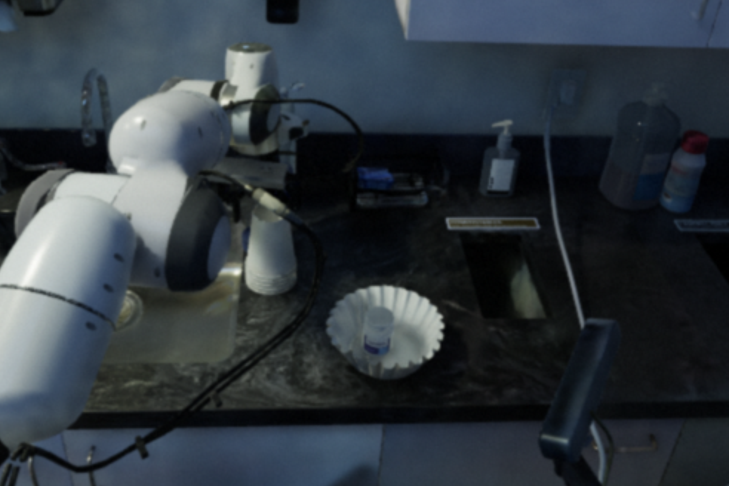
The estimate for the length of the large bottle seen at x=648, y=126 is 0.22 metres.
